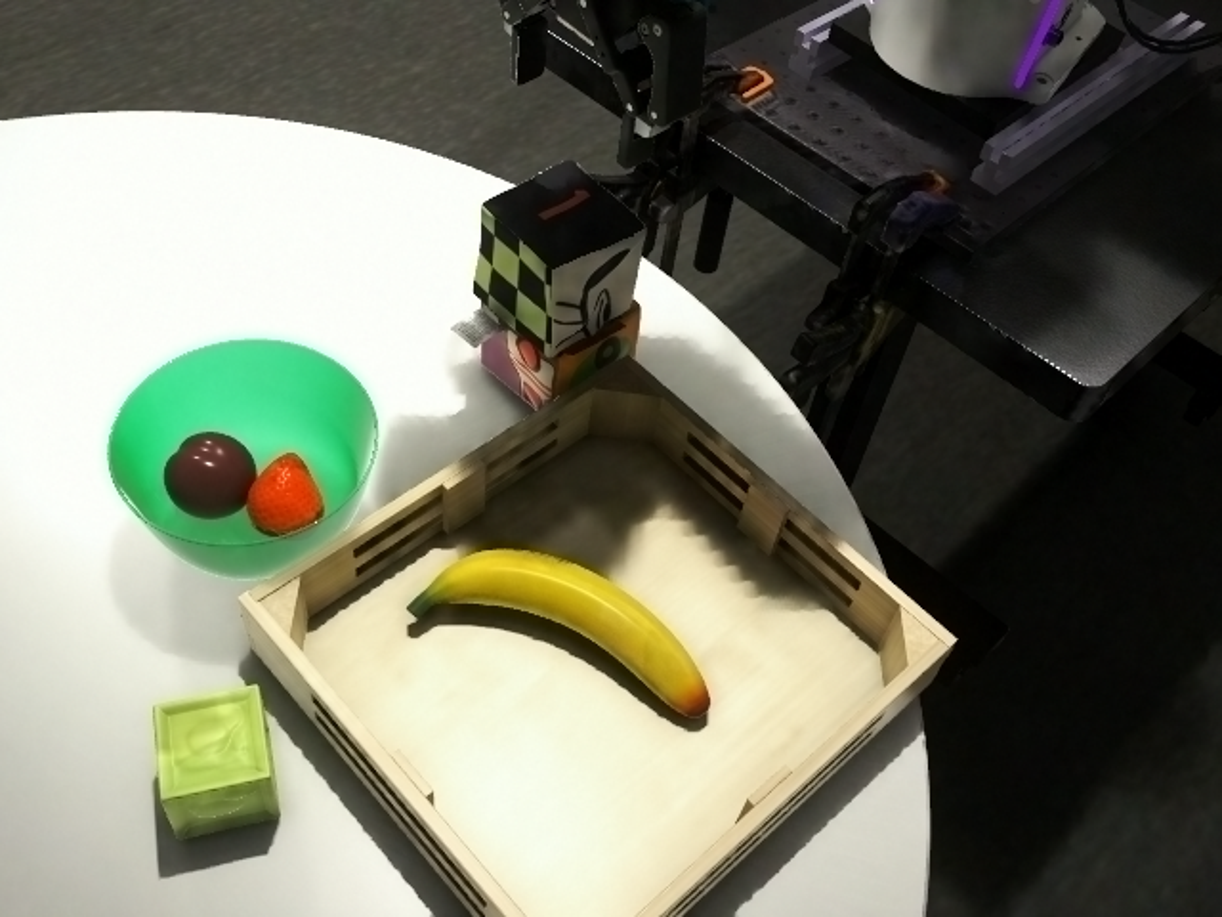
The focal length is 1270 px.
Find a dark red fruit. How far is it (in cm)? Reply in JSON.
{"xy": [197, 482], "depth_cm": 74.5}
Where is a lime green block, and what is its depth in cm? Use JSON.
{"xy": [235, 780], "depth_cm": 63.7}
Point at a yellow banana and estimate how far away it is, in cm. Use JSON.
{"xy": [571, 589], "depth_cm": 73.8}
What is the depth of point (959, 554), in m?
1.738
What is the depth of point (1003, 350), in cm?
94.0
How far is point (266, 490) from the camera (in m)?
0.751
